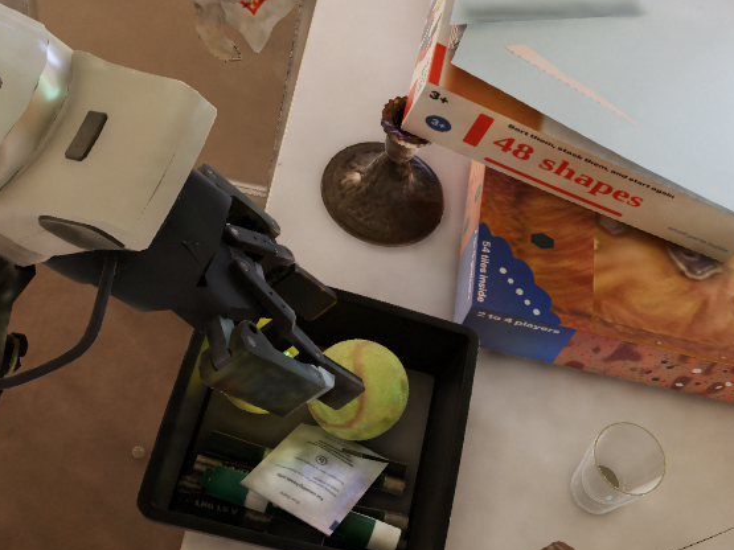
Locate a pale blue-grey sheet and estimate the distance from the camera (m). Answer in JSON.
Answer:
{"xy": [636, 24], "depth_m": 0.694}

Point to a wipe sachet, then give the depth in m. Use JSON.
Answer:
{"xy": [333, 485], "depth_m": 0.586}

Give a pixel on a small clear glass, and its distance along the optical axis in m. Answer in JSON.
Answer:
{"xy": [622, 463], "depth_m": 0.633}

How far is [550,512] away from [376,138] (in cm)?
32.2

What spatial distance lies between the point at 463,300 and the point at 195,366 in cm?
19.0

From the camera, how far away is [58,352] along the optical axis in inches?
70.02

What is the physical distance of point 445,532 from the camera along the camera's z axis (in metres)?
0.559

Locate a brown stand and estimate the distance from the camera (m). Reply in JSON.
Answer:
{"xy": [398, 212], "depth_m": 0.721}

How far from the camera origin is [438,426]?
2.062 feet

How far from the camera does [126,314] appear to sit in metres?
1.843

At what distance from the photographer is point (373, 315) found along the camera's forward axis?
635mm

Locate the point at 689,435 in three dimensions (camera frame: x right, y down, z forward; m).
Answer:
(0.239, 0.119, 0.681)

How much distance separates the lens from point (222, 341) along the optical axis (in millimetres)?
447

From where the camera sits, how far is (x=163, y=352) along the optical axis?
182.0cm

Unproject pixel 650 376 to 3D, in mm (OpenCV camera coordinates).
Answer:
(209, 74, 684)

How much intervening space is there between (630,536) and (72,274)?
0.401 m

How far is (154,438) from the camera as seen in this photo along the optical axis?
1.734 metres
